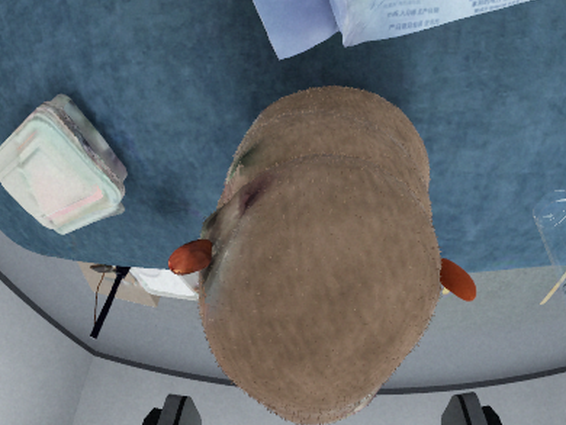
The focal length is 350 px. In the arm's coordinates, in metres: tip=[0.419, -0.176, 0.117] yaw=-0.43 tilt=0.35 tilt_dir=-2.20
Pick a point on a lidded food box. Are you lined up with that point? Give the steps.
Lidded food box: at (66, 167)
Spot straight below the gripper: (339, 89)
Error right in the image ≈ -0.255 m
Error up in the image ≈ -0.053 m
Image right, in the arm's axes = (cos(yaw), sin(yaw)) = (cos(-0.43), sin(-0.43)) = (0.909, -0.417)
Image up, in the arm's axes = (-sin(yaw), cos(yaw)) = (0.417, 0.909)
Move = error right × image right + error up × image up = -0.255 × (0.909, -0.417) + (-0.053) × (0.417, 0.909) = (-0.254, 0.058) m
Target = tip + move = (0.419, -0.176) + (-0.254, 0.058) = (0.165, -0.118) m
Distance to move = √((-0.254)² + 0.058²) = 0.261 m
Lined up (within 0.02 m)? 0.261 ≥ 0.02, so no
